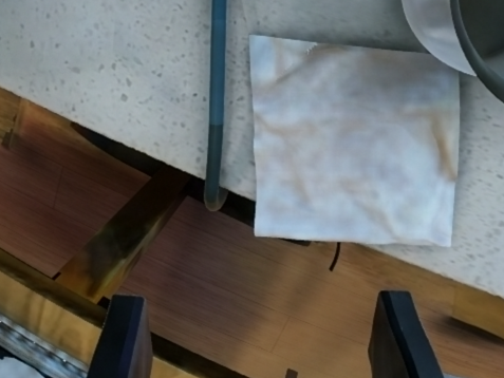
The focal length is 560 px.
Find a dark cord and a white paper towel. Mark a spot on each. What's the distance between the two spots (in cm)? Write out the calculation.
Dark cord: at (217, 102), depth: about 30.7 cm
White paper towel: at (346, 126), depth: about 31.5 cm
Difference in the image plane: about 7.4 cm
Depth difference = 31.5 - 30.7 = 0.8 cm
Straight-line distance = sqrt(difference in the image plane^2 + depth difference^2) = sqrt(7.4^2 + 0.8^2) = 7.4 cm
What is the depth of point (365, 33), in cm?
30.9
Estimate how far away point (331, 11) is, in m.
0.31
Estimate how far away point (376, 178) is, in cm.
31.7
